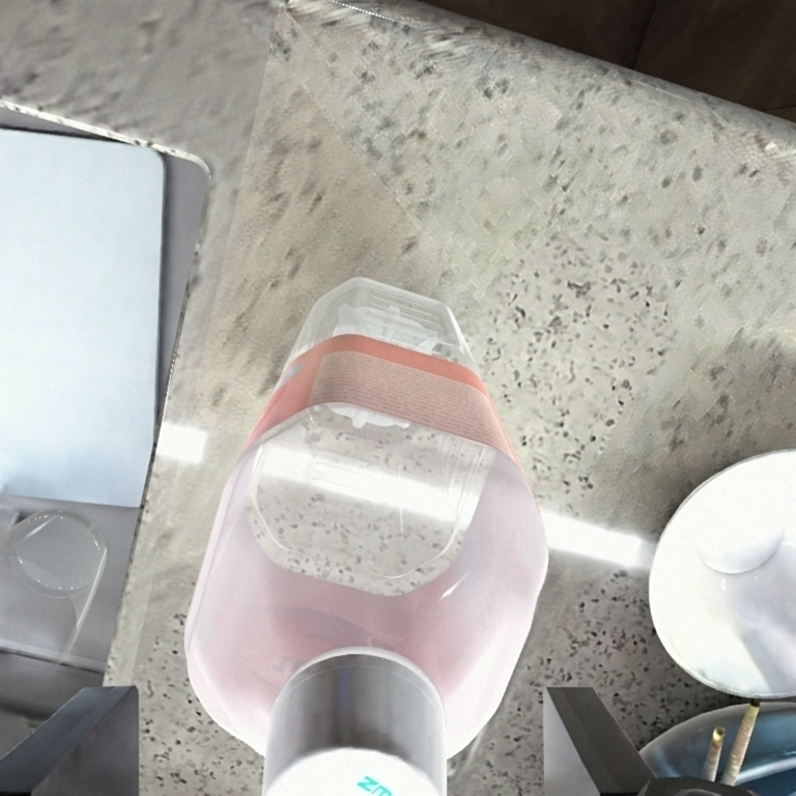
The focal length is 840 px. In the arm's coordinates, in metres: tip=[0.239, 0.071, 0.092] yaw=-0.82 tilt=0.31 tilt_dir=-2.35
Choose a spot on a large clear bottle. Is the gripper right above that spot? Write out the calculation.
Large clear bottle: at (386, 405)
Going straight down, the gripper lands at: (351, 614)
Gap right in the image ≈ 0.007 m
Gap up in the image ≈ 0.026 m
Image right, in the arm's axes = (cos(yaw), sin(yaw)) = (cos(-0.82), sin(-0.82)) = (0.682, -0.731)
Image up, in the arm's axes = (-sin(yaw), cos(yaw)) = (0.731, 0.682)
Move = gap right · image right + gap up · image up = 0.007 · (0.682, -0.731) + 0.026 · (0.731, 0.682) = (0.024, 0.013) m
Goal = tip + move = (0.239, 0.071) + (0.024, 0.013) = (0.263, 0.084) m
Length of the move = √(0.024² + 0.013²) = 0.027 m
Lined up (within 0.02 m)? 0.027 ≥ 0.02, so no
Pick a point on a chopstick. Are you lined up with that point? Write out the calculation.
Chopstick: at (746, 723)
Going straight down, the gripper lands at: (351, 614)
Gap right in the image ≈ 0.148 m
Gap up in the image ≈ -0.131 m
Image right, in the arm's axes = (cos(yaw), sin(yaw)) = (cos(-0.82), sin(-0.82)) = (0.682, -0.731)
Image up, in the arm's axes = (-sin(yaw), cos(yaw)) = (0.731, 0.682)
Move = gap right · image right + gap up · image up = 0.148 · (0.682, -0.731) + (-0.131) · (0.731, 0.682) = (0.005, -0.198) m
Goal = tip + move = (0.239, 0.071) + (0.005, -0.198) = (0.244, -0.127) m
Length of the move = √(0.005² + (-0.198)²) = 0.198 m
Lined up (within 0.02 m)? 0.198 ≥ 0.02, so no
